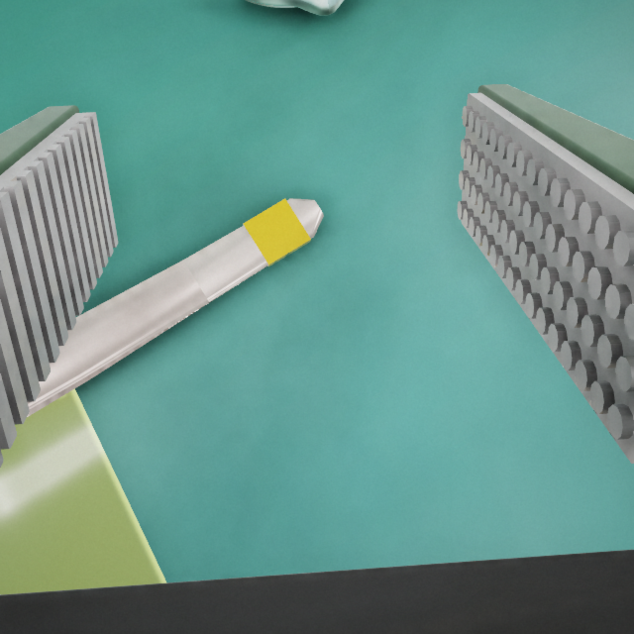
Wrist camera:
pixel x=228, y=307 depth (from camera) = 6in
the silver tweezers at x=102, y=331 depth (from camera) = 5in
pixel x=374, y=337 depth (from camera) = 6in
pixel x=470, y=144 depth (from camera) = 5in
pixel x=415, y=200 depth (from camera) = 6in
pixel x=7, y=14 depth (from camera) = 6in
